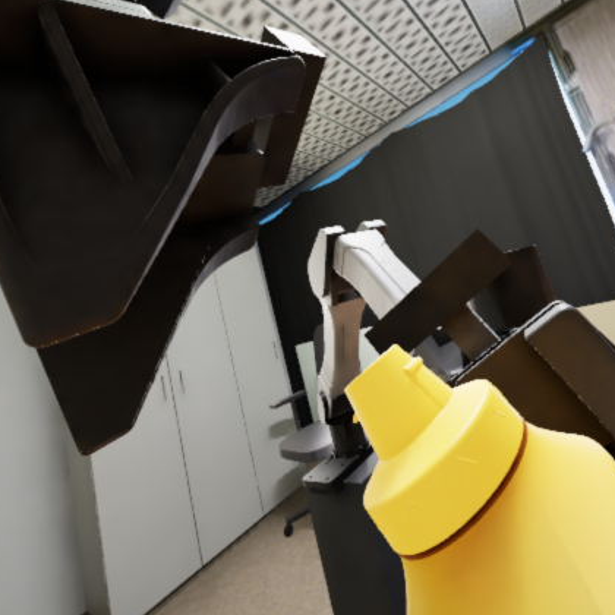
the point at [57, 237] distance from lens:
0.07 metres
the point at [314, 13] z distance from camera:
1.22 metres
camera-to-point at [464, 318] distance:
0.18 metres
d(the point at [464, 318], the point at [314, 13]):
1.66 metres
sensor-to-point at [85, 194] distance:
0.07 metres
